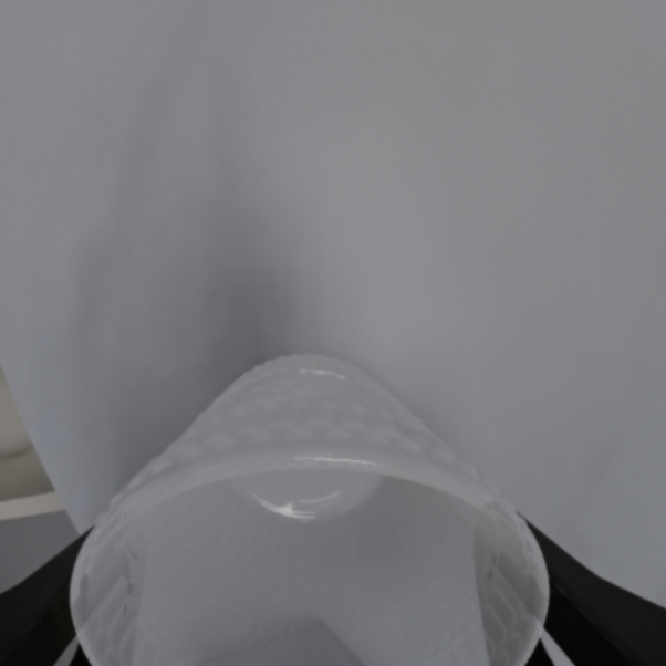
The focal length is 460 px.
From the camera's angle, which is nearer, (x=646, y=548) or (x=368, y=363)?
(x=368, y=363)

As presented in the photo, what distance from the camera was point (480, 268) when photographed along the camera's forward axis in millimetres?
154

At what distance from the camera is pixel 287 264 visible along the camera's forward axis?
149 mm

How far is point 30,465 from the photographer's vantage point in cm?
26.7

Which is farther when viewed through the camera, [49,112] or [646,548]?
[646,548]

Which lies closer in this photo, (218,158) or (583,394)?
(218,158)

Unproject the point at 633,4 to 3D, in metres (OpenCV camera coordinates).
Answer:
(0.146, -0.146, 0.141)

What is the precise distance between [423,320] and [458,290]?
0.016m

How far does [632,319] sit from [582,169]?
0.065m

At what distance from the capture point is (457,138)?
14.6 centimetres

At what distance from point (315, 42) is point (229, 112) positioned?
0.040 metres

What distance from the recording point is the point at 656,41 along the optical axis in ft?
0.474

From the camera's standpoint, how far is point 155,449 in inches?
6.16

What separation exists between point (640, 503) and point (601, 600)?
170 millimetres

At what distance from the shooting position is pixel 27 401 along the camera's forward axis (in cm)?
15.0

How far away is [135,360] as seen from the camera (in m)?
0.151

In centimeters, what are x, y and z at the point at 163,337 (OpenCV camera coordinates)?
(-5.8, 0.3, 15.0)
